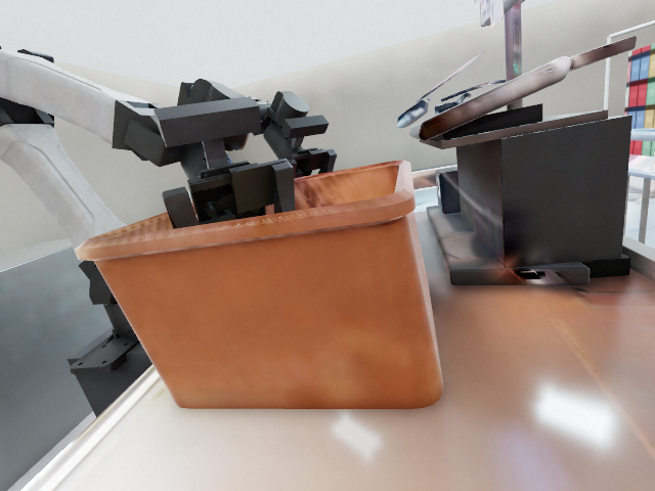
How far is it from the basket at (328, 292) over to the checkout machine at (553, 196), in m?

0.317

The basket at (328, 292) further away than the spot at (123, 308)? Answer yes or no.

no

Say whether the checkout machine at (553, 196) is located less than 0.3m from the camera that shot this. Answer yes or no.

no

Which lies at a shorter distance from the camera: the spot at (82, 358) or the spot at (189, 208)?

spot at (189, 208)

